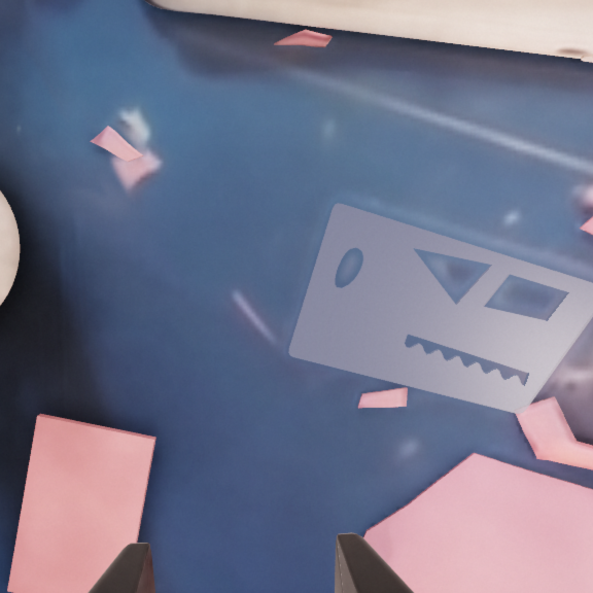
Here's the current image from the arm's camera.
Report the distance the plastic stencil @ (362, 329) lies ahead of the fingertips along the gripper's heading. Use inches.
Answer: 4.8
Robot, how far forward along the tool axis is the angled pink scrap @ (533, 421) from your fingertips? Use inches.
Answer: 4.3
Is the robot's tool lined up with the pink scrap @ (124, 152), allowing 0.8 inches of error? Yes or no?
Answer: No
